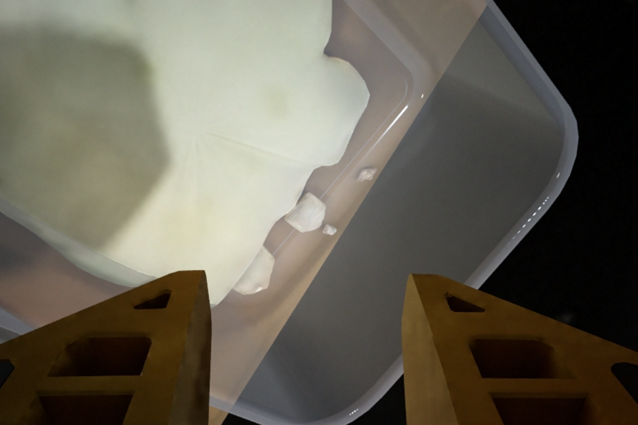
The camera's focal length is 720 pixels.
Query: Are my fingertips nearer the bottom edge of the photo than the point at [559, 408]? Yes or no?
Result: No.
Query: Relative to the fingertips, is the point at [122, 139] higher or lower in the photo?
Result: The point at [122, 139] is higher in the photo.
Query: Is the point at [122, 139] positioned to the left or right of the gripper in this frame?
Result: Going by the photo, left.
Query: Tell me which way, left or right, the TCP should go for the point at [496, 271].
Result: Right, I think.
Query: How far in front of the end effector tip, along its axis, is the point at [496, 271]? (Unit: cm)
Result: 8.6cm in the pointing direction.
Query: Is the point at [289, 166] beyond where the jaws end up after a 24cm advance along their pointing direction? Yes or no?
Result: no
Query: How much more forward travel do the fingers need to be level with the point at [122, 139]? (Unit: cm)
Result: About 8.0cm.
